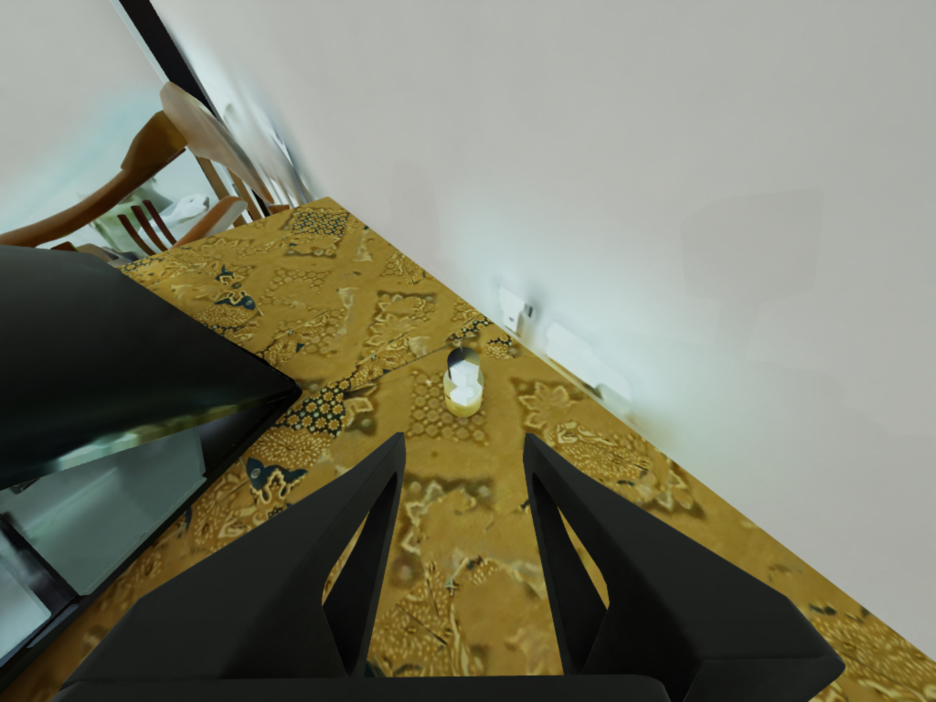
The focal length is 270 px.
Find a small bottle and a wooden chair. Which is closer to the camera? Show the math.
Small bottle: pixel (460, 403), depth ≈ 21.9 cm
Wooden chair: pixel (194, 120), depth ≈ 49.5 cm
Comparison: 21.9 < 49.5
Closer to the camera: small bottle
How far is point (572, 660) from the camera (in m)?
0.069
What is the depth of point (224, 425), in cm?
22.6
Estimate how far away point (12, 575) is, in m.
0.165
